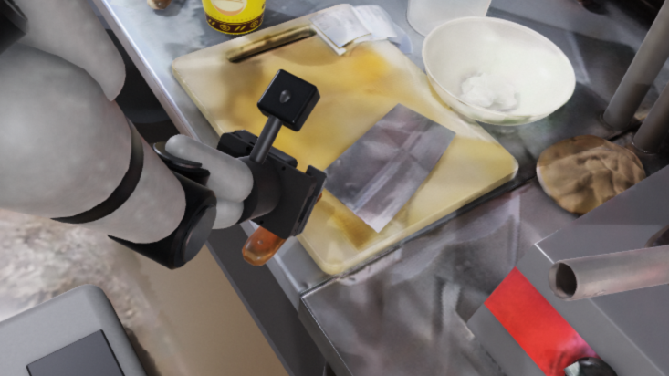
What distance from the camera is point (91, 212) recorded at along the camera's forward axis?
315mm

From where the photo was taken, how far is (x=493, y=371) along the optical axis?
0.662 m

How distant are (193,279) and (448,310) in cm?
105.4

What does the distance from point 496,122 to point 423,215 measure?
17.3cm

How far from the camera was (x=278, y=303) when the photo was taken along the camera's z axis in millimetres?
1388

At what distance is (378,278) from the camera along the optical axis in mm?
721

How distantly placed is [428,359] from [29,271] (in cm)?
126.8

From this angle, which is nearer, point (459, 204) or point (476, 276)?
point (476, 276)

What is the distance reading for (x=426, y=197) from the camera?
2.550 ft

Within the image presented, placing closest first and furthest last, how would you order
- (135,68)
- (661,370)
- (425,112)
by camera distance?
1. (661,370)
2. (425,112)
3. (135,68)

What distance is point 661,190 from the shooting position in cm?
66.5

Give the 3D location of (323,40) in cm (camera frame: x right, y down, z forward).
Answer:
(-1.6, -21.1, 94.9)

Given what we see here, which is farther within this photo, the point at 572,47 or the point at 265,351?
the point at 265,351

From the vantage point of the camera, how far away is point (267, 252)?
2.259 ft

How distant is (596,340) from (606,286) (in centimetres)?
17.8

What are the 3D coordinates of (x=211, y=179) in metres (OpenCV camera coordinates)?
(-0.100, -0.007, 0.540)

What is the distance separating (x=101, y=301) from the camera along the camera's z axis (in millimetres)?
1383
